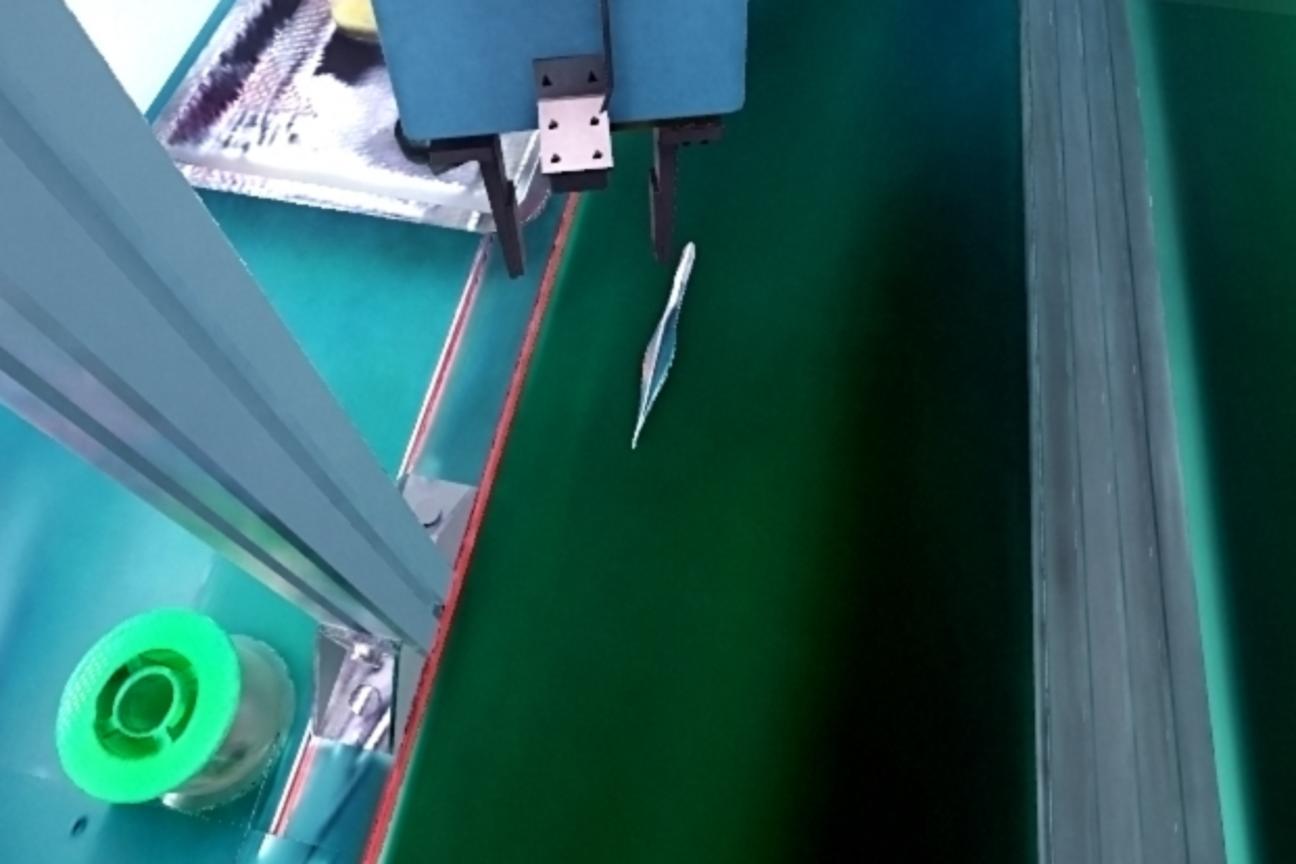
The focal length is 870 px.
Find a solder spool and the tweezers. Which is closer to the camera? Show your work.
Solder spool: at (117, 708), depth ~ 31.5 cm
Tweezers: at (656, 378), depth ~ 44.0 cm
Comparison: 31.5 < 44.0
Answer: solder spool
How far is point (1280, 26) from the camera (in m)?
0.56
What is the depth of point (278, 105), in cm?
54.2
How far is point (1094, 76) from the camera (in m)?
0.53
